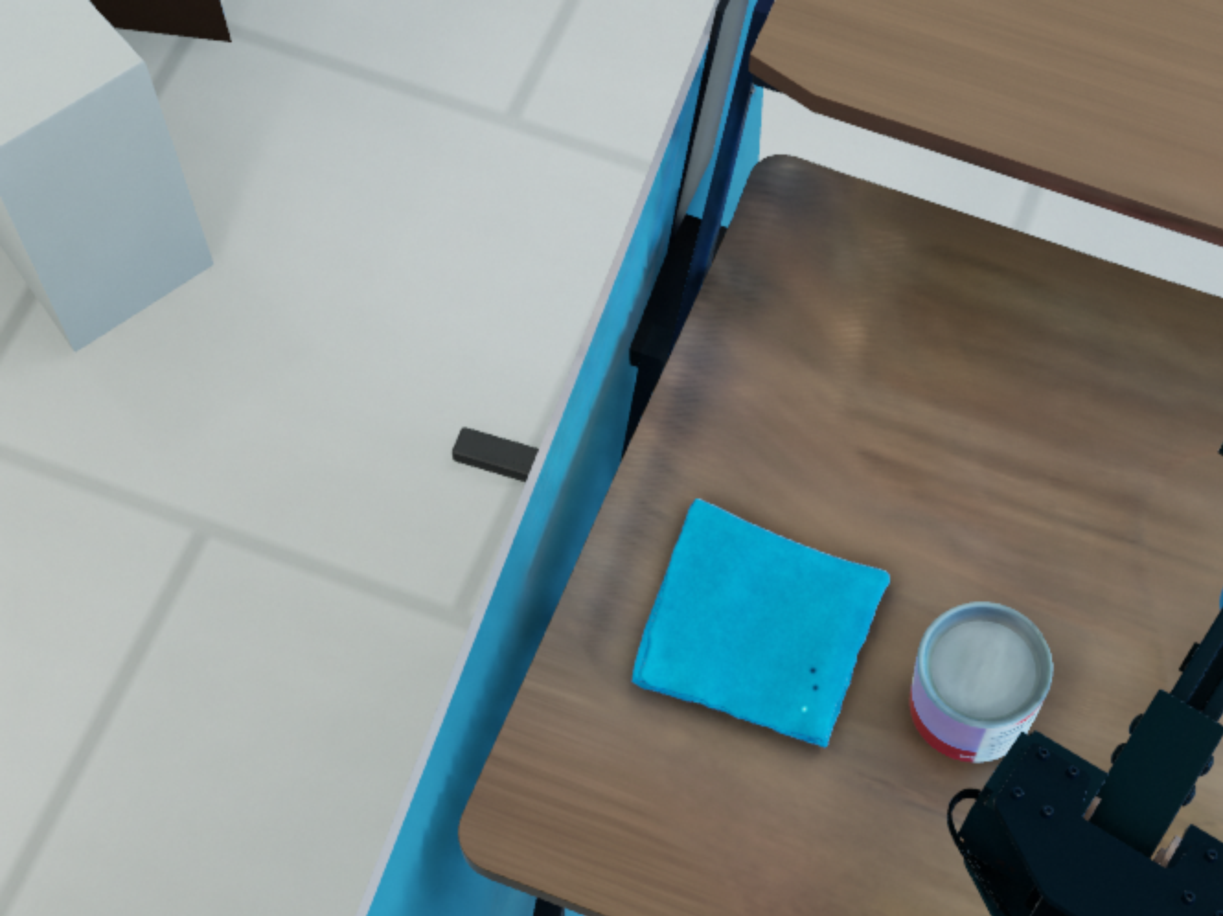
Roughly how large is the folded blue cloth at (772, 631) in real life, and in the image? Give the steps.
True span ≈ 10.8 cm
Edges: (660, 589), (854, 663)
Span in pixels = √((854 − 660)² + (663 − 589)²) = 208 px
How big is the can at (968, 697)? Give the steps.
True span ≈ 8.1 cm
Edges: (941, 752), (1013, 609)
Span in pixels = √((1013 − 941)² + (752 − 609)²) = 160 px
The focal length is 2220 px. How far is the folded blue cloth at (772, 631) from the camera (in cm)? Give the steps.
Depth = focal length × true span / span in pixels = 2220 × 10.8 / 208 = 115.3 cm
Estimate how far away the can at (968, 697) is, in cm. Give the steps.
Depth = focal length × true span / span in pixels = 2220 × 8.1 / 160 = 112.4 cm
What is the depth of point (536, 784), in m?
1.109
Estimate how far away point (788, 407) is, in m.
1.204
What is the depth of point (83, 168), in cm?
185.0
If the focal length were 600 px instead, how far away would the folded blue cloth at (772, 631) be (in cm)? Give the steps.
Depth = focal length × true span / span in pixels = 600 × 10.8 / 208 = 31.2 cm
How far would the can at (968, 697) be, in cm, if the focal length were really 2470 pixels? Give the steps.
Depth = focal length × true span / span in pixels = 2470 × 8.1 / 160 = 125.0 cm
